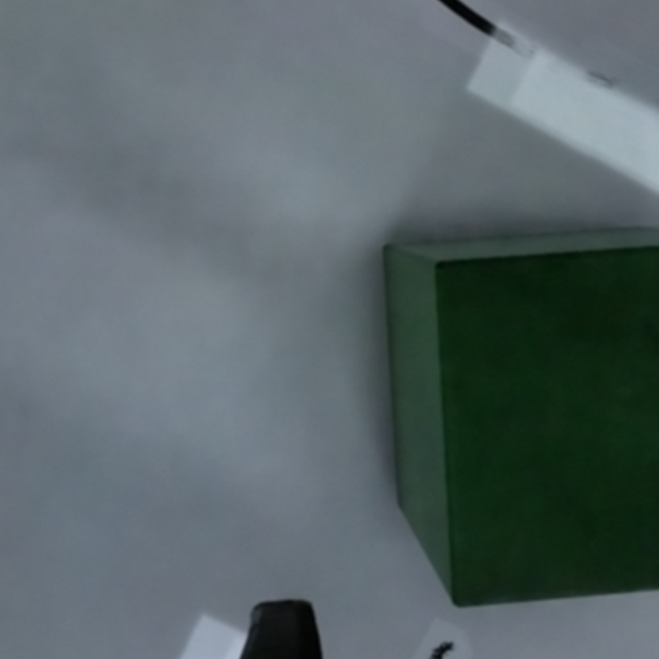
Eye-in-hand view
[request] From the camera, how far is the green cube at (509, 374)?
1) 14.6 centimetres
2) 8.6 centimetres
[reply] 1
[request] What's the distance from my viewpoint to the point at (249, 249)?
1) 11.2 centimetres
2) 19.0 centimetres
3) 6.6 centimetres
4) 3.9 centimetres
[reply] 2
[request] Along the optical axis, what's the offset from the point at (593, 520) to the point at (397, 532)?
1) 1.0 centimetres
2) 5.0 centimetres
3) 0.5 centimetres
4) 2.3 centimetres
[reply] 2
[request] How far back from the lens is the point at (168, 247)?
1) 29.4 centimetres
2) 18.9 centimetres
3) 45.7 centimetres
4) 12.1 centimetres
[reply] 2
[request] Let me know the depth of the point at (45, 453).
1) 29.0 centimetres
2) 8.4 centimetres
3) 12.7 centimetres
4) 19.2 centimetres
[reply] 4
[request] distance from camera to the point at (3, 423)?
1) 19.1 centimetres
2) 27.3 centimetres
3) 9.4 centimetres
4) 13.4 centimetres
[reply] 1
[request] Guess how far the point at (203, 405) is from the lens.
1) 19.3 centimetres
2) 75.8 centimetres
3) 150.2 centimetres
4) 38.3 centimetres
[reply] 1
